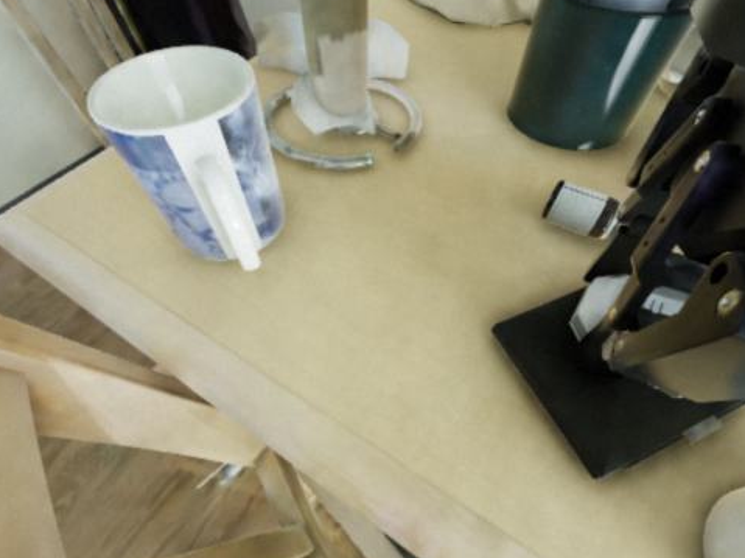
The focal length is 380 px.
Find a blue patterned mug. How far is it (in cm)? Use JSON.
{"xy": [226, 196], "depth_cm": 16.7}
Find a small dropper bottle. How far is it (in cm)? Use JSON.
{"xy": [599, 213], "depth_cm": 22.3}
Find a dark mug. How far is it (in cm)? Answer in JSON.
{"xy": [560, 75], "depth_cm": 25.8}
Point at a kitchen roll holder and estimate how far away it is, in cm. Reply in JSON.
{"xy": [282, 94], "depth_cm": 33.3}
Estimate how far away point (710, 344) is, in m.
0.08
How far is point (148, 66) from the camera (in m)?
0.20
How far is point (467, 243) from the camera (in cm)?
24.3
